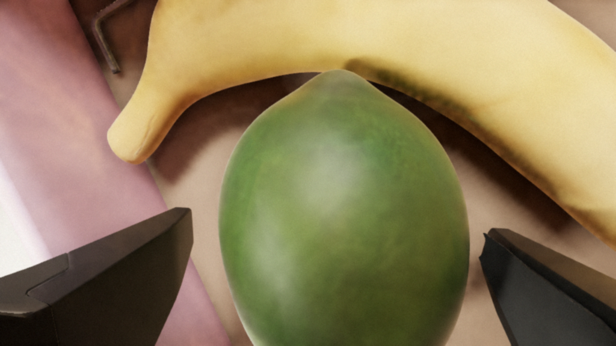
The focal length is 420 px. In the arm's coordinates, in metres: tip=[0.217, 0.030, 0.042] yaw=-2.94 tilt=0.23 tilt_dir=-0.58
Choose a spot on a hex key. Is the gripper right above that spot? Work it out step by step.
Hex key: at (109, 12)
Spot straight below the gripper: (345, 212)
Offset right in the picture: about -0.078 m
Offset up in the picture: about 0.057 m
Picture right, in the arm's axes = (cos(yaw), sin(yaw)) = (cos(-2.94), sin(-2.94)) = (-0.980, -0.200)
Picture up, in the arm's axes = (-sin(yaw), cos(yaw)) = (0.200, -0.980)
Move = offset right * picture right + offset up * picture up = -0.078 * (-0.980, -0.200) + 0.057 * (0.200, -0.980) = (0.088, -0.040) m
Goal = tip + move = (0.217, 0.030) + (0.088, -0.040) = (0.305, -0.010) m
Length of the move = sqrt(0.088^2 + (-0.040)^2) = 0.097 m
Lined up (within 0.02 m)? 0.097 >= 0.02, so no
